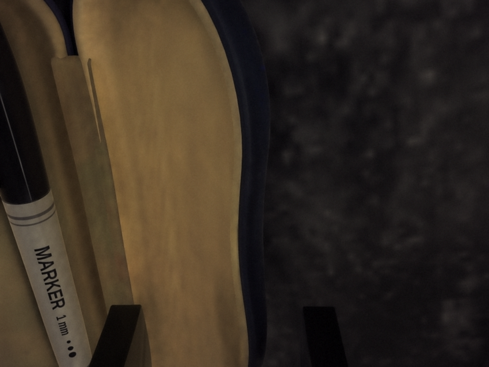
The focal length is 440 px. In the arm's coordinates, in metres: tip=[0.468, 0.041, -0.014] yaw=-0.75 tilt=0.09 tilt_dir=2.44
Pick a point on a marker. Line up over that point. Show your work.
Marker: pixel (47, 288)
Where the gripper would land: (232, 280)
Gap right in the image ~ -0.056 m
Gap up in the image ~ -0.014 m
Image right, in the arm's axes = (cos(yaw), sin(yaw)) = (cos(-0.75), sin(-0.75)) = (0.732, -0.682)
Image up, in the arm's axes = (-sin(yaw), cos(yaw)) = (0.682, 0.732)
Move = gap right * image right + gap up * image up = -0.056 * (0.732, -0.682) + (-0.014) * (0.682, 0.732) = (-0.051, 0.028) m
Goal = tip + move = (0.468, 0.041) + (-0.051, 0.028) = (0.417, 0.069) m
Distance to move = sqrt((-0.051)**2 + 0.028**2) = 0.058 m
Lined up to begin with (within 0.02 m)? 0.058 >= 0.02, so no
